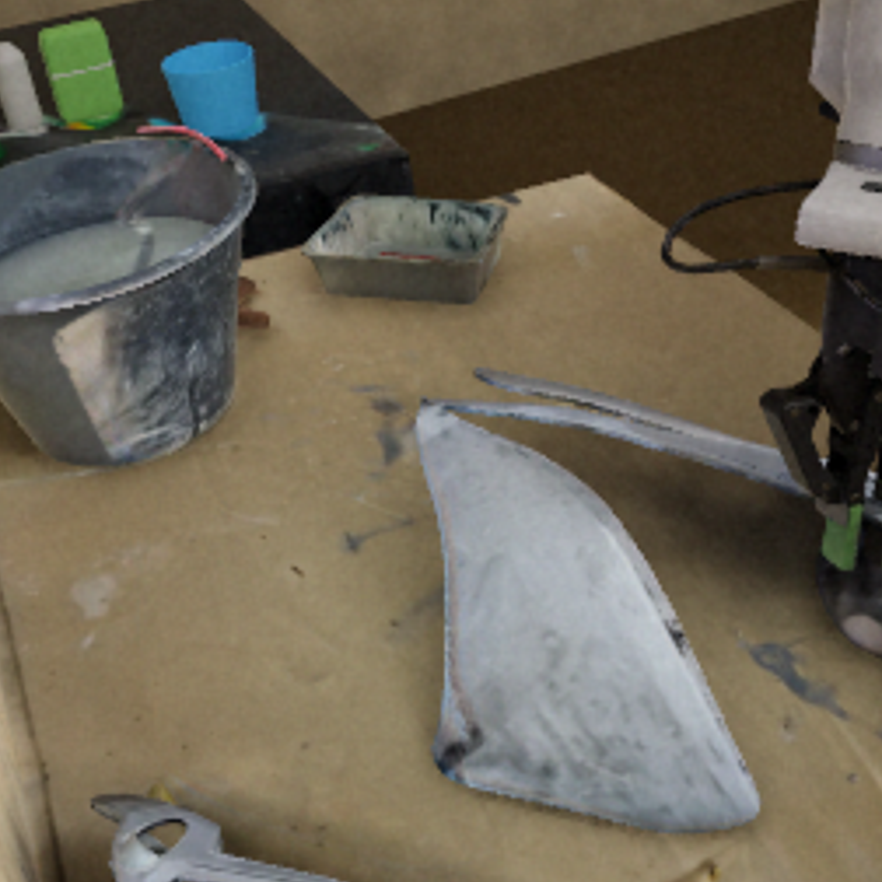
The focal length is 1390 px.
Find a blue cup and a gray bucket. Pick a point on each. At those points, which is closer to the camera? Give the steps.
Blue cup: pixel (229, 99), depth ≈ 184.9 cm
Gray bucket: pixel (33, 257), depth ≈ 122.8 cm
Depths: 122.8 < 184.9
Closer: gray bucket
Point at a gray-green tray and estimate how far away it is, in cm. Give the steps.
Position in the image: (460, 253)
Opposite edges: (304, 241), (500, 255)
Size in pixels = √((500 − 304)² + (255 − 241)²) = 196 px
True size ≈ 19.2 cm
Depth = focal length × true size / size in pixels = 1390 × 19.2 / 196 = 136.2 cm
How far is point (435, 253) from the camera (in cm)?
140.5
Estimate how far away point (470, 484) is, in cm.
89.8
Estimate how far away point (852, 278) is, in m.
0.69
